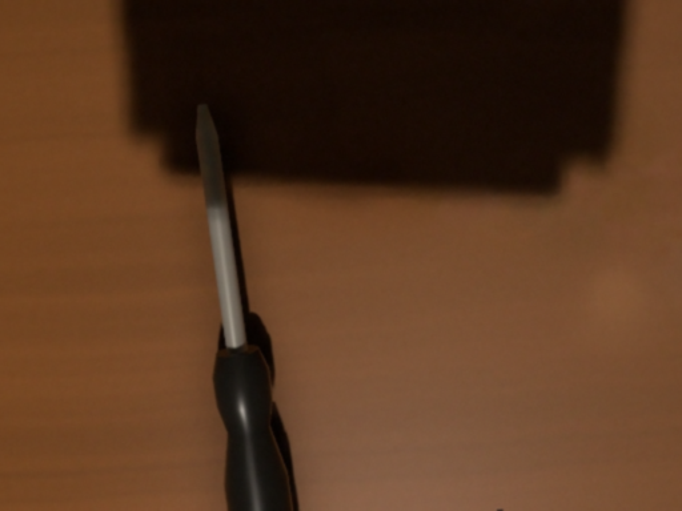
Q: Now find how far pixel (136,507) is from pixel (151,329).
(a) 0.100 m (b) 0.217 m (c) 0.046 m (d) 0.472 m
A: c
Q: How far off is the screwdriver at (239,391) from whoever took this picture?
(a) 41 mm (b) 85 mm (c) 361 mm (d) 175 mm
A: d
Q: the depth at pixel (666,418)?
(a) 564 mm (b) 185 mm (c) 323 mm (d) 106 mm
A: b
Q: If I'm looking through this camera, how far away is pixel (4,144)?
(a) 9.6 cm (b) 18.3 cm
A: b
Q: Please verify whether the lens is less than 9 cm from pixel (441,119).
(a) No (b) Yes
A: a
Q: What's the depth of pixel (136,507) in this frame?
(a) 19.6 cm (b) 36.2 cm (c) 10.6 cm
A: a
